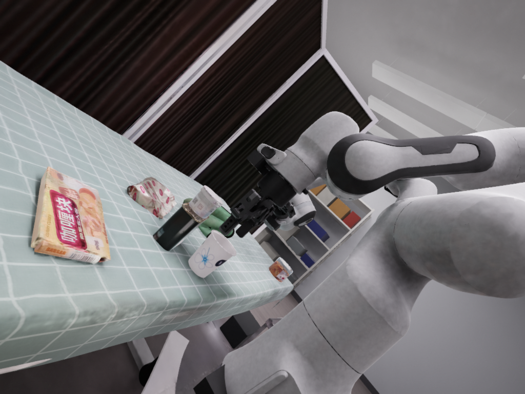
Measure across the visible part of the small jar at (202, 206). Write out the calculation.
Real size ≈ 4.7 cm
Opposite edges: (194, 197), (210, 214)
Size in pixels = √((210 - 194)² + (214 - 197)²) = 23 px
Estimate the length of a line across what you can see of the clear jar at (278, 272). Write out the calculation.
Real size ≈ 8.0 cm
Opposite edges: (271, 264), (285, 279)
Size in pixels = √((285 - 271)² + (279 - 264)²) = 21 px
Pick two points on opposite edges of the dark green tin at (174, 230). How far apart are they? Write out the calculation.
Real size ≈ 8.5 cm
Opposite edges: (160, 245), (191, 214)
Size in pixels = √((191 - 160)² + (245 - 214)²) = 44 px
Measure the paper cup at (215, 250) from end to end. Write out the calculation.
Real size ≈ 10.1 cm
Opposite edges: (194, 272), (227, 239)
Size in pixels = √((227 - 194)² + (272 - 239)²) = 47 px
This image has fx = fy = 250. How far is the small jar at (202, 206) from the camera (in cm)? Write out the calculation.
Depth = focal length × real size / size in pixels = 250 × 4.7 / 23 = 51.1 cm
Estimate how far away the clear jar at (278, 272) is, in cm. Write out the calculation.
Depth = focal length × real size / size in pixels = 250 × 8.0 / 21 = 95.2 cm
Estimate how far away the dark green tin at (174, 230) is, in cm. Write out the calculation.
Depth = focal length × real size / size in pixels = 250 × 8.5 / 44 = 48.3 cm
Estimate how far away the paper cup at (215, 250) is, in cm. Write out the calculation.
Depth = focal length × real size / size in pixels = 250 × 10.1 / 47 = 53.7 cm
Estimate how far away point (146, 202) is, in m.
0.56
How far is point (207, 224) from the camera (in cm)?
75.7
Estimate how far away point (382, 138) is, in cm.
40.4
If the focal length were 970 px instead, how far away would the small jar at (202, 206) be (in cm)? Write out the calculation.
Depth = focal length × real size / size in pixels = 970 × 4.7 / 23 = 198.2 cm
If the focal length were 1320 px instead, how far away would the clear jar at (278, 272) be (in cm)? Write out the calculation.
Depth = focal length × real size / size in pixels = 1320 × 8.0 / 21 = 502.9 cm
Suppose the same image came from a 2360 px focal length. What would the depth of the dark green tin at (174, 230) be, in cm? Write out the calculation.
Depth = focal length × real size / size in pixels = 2360 × 8.5 / 44 = 455.9 cm
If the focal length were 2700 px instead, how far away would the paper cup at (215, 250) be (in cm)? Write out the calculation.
Depth = focal length × real size / size in pixels = 2700 × 10.1 / 47 = 580.2 cm
